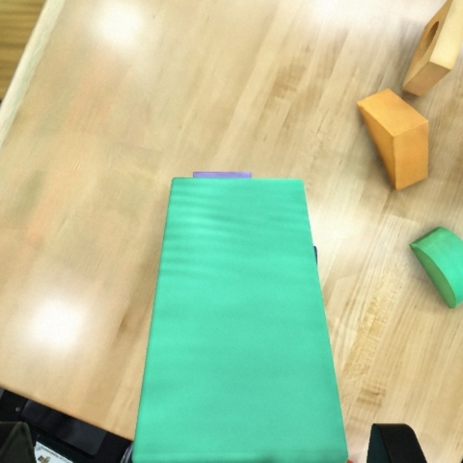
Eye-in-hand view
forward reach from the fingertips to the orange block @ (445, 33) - 363 mm.
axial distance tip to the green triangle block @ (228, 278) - 18 mm.
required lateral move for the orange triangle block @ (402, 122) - Right.
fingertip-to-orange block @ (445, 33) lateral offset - Right 183 mm.
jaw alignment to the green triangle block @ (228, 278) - Right 4 mm; up 27 mm.
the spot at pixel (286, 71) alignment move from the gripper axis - Right 46 mm; up 65 mm.
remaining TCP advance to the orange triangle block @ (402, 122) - 367 mm.
